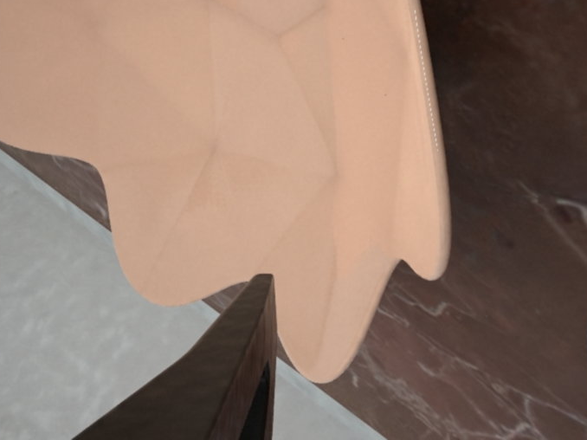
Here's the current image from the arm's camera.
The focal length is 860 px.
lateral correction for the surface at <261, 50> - 0.043 m to the left
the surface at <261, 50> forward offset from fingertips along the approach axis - 0.154 m
